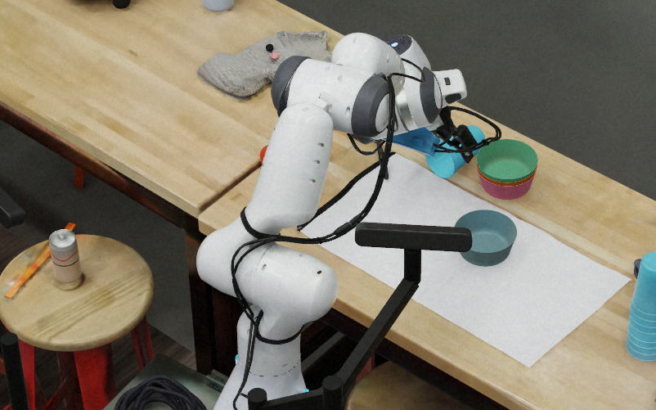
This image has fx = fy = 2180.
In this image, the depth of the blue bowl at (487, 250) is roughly 417 cm.
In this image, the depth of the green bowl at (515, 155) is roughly 434 cm.
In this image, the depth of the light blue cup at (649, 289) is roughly 385 cm.
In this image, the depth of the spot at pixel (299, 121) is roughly 362 cm.
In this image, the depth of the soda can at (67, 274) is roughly 455 cm.
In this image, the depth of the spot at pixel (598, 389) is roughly 391 cm.
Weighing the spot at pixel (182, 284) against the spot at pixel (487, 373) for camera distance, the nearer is the spot at pixel (487, 373).
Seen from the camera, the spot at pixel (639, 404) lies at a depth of 388 cm.
